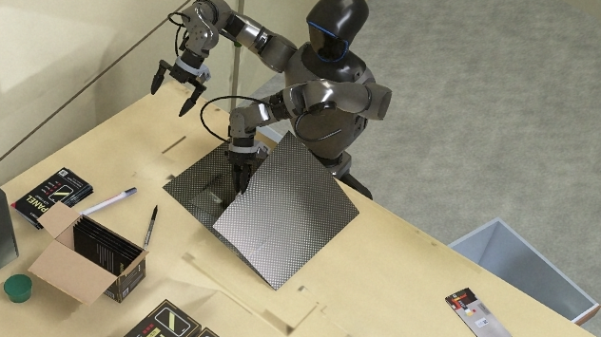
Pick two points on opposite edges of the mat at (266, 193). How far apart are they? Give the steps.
True size: about 32.0 cm
Endpoints: (219, 241), (309, 151)
Size in pixels = sqrt((309 - 219)^2 + (241 - 151)^2) = 127 px
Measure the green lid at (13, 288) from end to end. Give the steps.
True size: about 5.9 cm
Endpoints: (3, 288), (32, 288)
Size in pixels = 32 - 3 = 29 px
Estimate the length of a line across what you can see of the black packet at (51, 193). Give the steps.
True size: about 16.7 cm
Endpoints: (22, 215), (76, 175)
Size in pixels = sqrt((76 - 22)^2 + (215 - 175)^2) = 67 px
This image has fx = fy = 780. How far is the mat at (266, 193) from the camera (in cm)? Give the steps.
Distance = focal length * true size / size in pixels = 780 * 32.0 / 127 = 196.5 cm
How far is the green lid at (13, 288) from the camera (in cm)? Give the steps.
Distance = focal length * true size / size in pixels = 780 * 5.9 / 29 = 158.7 cm
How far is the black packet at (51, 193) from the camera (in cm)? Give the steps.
Distance = focal length * true size / size in pixels = 780 * 16.7 / 67 = 194.4 cm
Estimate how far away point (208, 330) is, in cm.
145.3
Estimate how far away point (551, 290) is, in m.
2.485
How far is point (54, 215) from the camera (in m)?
1.705
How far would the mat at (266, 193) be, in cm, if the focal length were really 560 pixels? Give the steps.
Distance = focal length * true size / size in pixels = 560 * 32.0 / 127 = 141.1 cm
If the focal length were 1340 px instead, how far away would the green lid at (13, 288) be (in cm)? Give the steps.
Distance = focal length * true size / size in pixels = 1340 * 5.9 / 29 = 272.6 cm
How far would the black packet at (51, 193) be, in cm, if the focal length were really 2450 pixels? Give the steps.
Distance = focal length * true size / size in pixels = 2450 * 16.7 / 67 = 610.7 cm
